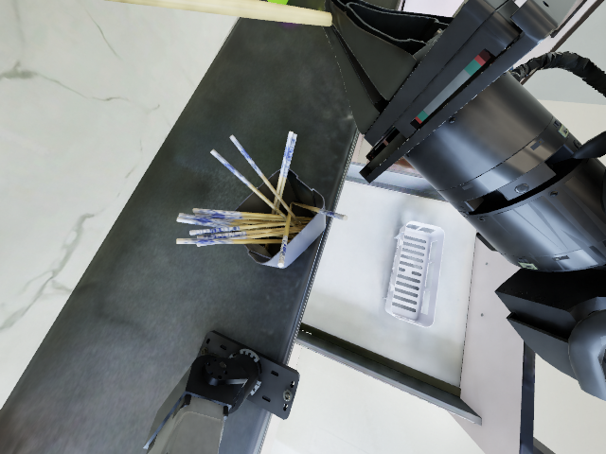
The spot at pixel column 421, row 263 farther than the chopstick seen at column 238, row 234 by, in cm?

23.5

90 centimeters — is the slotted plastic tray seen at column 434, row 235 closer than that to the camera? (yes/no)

Yes

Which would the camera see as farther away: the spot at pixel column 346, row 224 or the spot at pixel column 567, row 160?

spot at pixel column 346, row 224

